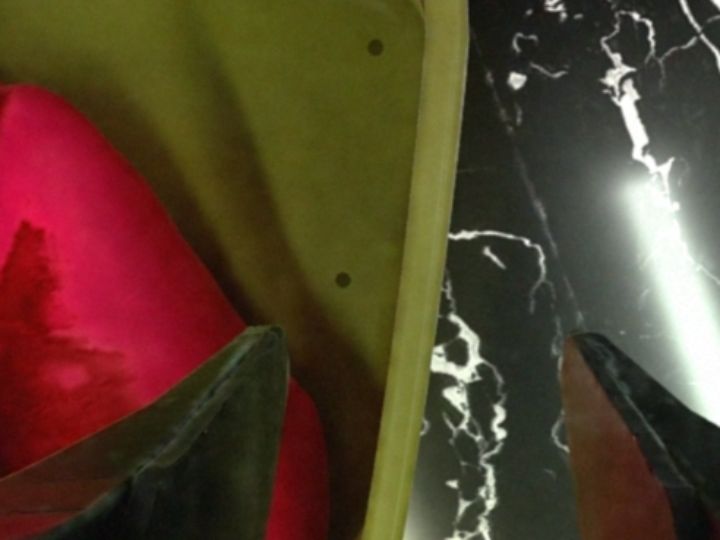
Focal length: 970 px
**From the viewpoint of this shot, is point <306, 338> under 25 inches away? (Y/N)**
Y

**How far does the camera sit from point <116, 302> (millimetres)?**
Around 292 millimetres

